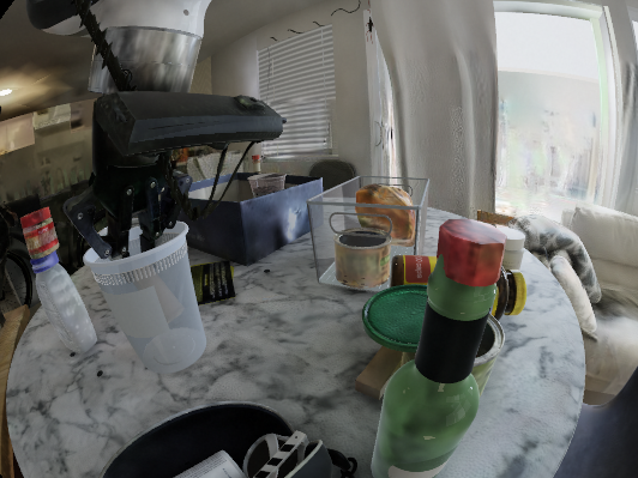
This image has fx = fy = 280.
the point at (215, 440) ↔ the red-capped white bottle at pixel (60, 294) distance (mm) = 255
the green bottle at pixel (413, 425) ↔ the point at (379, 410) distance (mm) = 122
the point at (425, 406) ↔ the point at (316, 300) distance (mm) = 280
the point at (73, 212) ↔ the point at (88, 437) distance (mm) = 205
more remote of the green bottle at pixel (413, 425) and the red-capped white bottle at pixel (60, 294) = red-capped white bottle
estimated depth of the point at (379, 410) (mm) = 197
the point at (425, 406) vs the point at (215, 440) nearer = point at (425, 406)
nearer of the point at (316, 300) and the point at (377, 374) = point at (377, 374)
